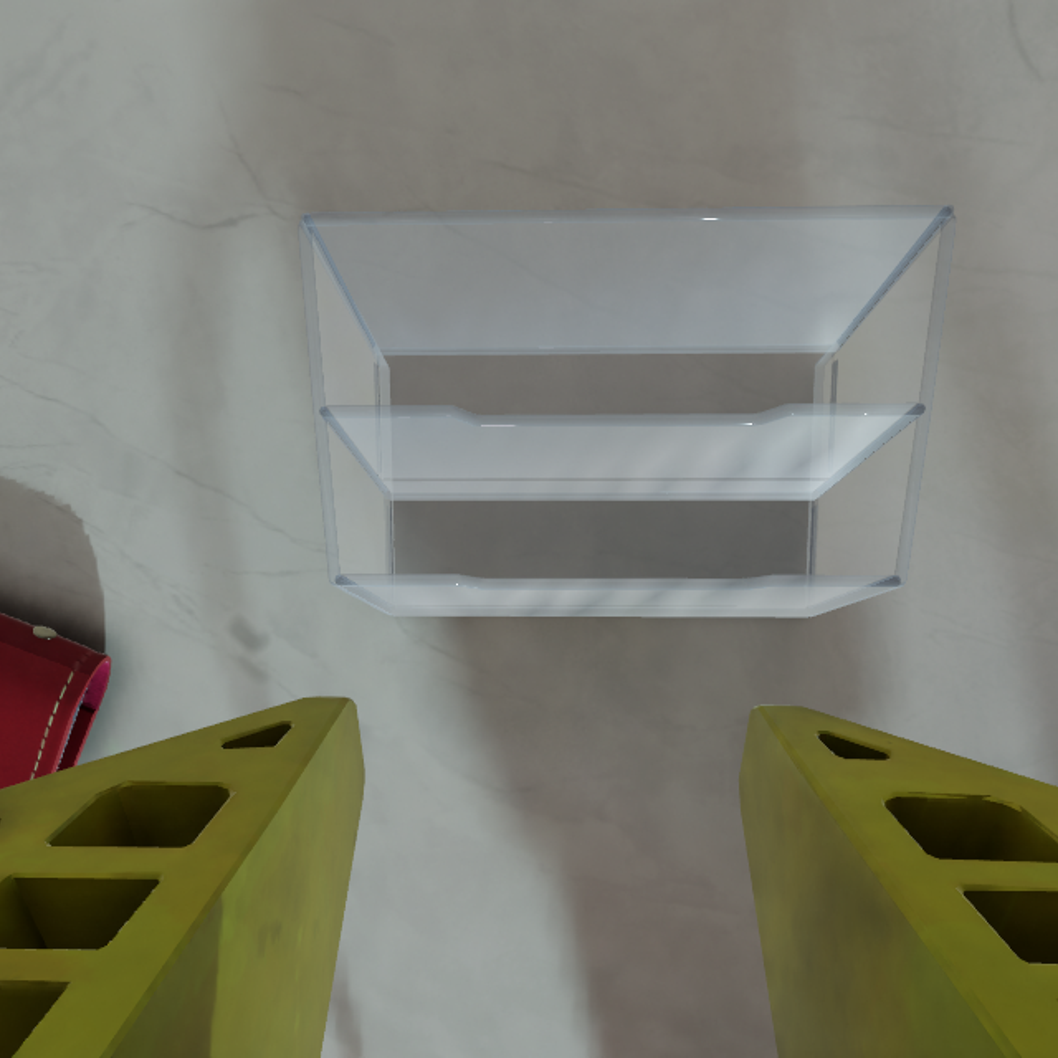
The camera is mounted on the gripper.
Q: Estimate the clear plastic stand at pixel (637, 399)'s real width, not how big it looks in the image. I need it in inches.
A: 4 in
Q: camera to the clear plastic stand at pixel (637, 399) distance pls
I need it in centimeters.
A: 19 cm
